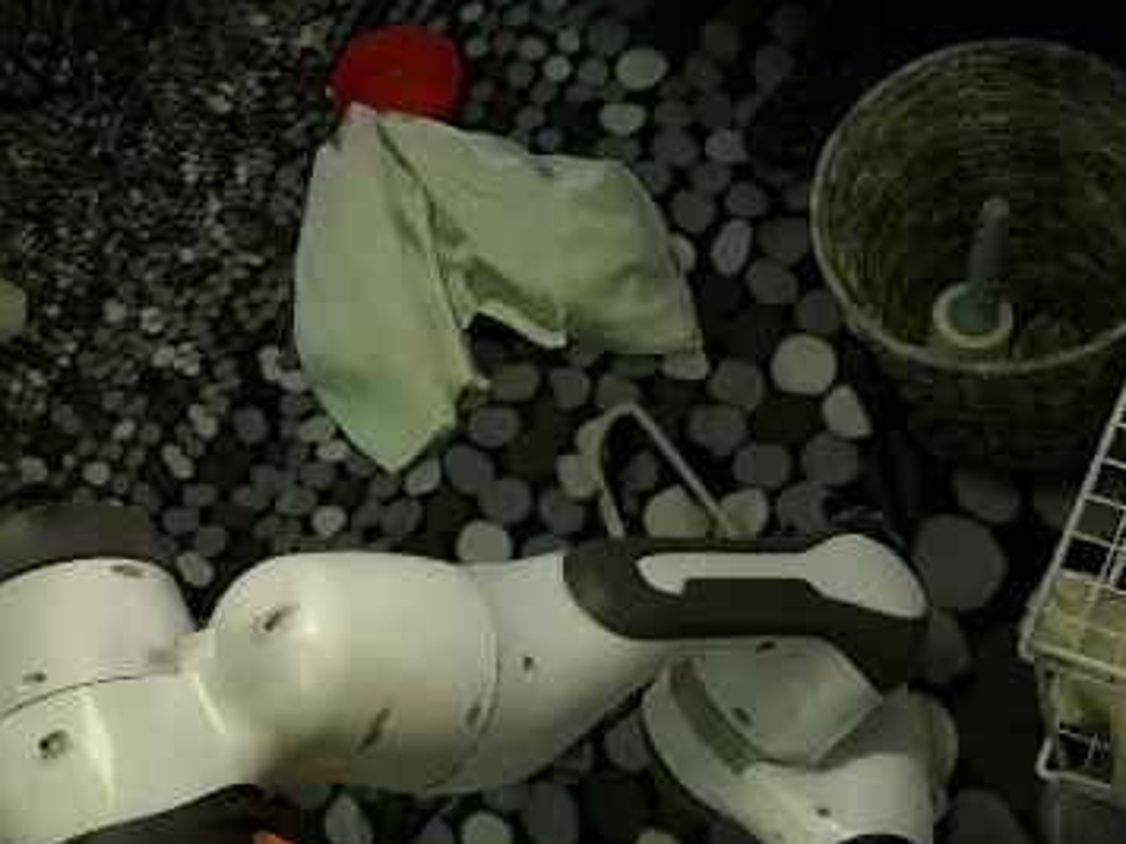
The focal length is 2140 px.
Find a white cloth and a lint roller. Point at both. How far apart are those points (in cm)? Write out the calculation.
White cloth: at (396, 213), depth ≈ 183.5 cm
Lint roller: at (982, 317), depth ≈ 166.3 cm
Gap in the image plane ≈ 48.7 cm
Depth gap = 183.5 - 166.3 = 17.2 cm
Straight-line distance = sqrt(gap in the image plane^2 + depth gap^2) = sqrt(48.7^2 + 17.2^2) = 51.6 cm
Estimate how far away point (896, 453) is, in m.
1.731
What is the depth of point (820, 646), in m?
1.121
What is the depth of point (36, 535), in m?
0.951
